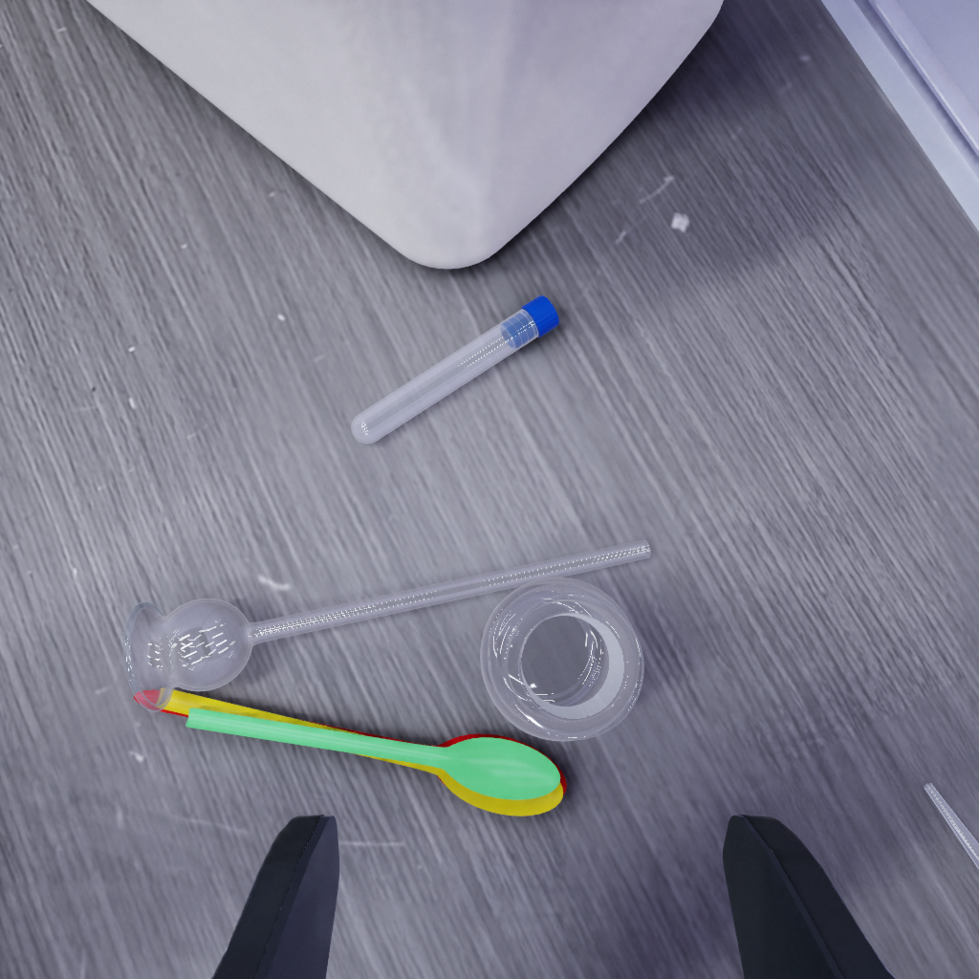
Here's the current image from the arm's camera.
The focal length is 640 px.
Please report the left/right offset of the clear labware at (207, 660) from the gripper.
Left: 0.09m.
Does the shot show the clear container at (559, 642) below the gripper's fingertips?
No.
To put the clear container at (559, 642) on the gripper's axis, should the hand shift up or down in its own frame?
Down.
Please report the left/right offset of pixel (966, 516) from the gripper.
Right: 0.17m.
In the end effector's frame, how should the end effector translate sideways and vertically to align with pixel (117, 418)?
Left: 0.15m; up: 0.05m.
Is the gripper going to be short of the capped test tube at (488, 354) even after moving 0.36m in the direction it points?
No.
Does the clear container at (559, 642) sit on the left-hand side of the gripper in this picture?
No.
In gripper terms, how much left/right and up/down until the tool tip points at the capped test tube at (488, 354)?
Left: 0.01m; up: 0.08m.
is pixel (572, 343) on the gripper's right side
Yes.
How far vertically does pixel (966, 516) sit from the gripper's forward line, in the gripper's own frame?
Up: 0.02m.
